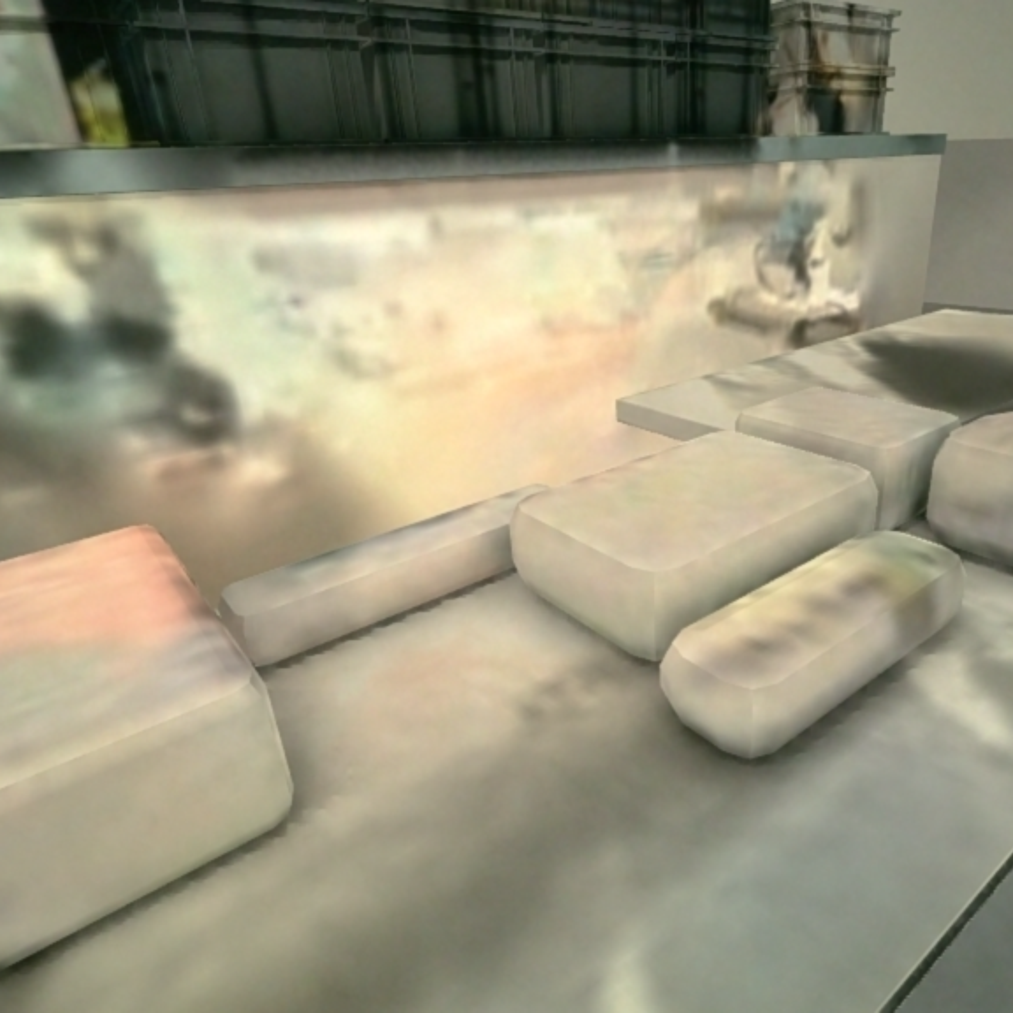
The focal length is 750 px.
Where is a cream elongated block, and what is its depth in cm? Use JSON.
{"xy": [853, 612], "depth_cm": 15.9}
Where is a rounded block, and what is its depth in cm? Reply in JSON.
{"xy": [78, 672], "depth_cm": 13.1}
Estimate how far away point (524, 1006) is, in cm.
10.8
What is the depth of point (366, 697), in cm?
17.5
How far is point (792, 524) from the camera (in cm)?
19.1
